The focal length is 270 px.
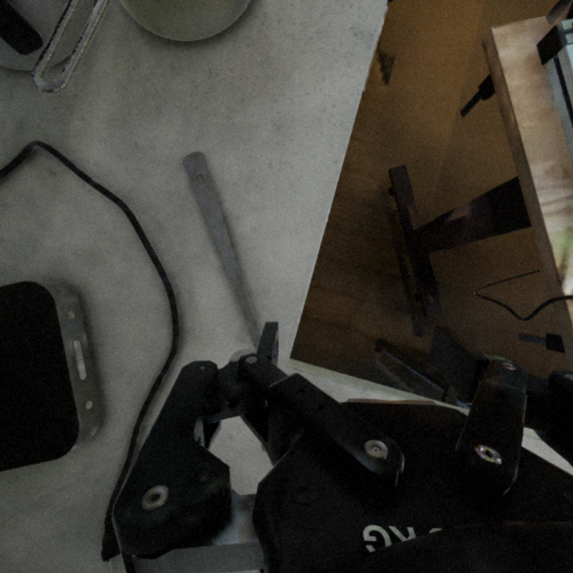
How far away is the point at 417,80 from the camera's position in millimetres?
1206

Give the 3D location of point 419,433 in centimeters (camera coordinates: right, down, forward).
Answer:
(3.8, 4.2, 7.9)

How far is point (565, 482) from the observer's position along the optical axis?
66mm

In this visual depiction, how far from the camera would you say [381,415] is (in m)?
0.086

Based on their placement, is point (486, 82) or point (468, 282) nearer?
point (486, 82)

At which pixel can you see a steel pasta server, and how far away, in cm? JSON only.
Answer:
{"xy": [193, 166], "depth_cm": 29.7}

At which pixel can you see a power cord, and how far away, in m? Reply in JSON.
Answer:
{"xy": [107, 544], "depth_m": 0.273}

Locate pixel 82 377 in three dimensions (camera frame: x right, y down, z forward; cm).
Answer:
(-20.4, 9.2, 27.5)

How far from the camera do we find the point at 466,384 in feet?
0.396

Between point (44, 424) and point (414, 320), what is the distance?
121.7 cm

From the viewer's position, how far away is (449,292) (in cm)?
118.8

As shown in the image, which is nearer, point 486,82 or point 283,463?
point 283,463

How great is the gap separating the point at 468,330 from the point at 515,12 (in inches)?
55.77

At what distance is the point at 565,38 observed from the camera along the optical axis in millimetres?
427

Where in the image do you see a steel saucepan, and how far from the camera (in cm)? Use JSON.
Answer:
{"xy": [207, 15], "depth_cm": 26.8}

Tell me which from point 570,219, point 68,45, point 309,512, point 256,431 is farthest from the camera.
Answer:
point 570,219

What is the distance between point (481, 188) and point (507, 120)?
2.821 ft

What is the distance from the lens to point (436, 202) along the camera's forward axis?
1195mm

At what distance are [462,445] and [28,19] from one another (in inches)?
17.82

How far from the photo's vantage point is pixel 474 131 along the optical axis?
1.196 m
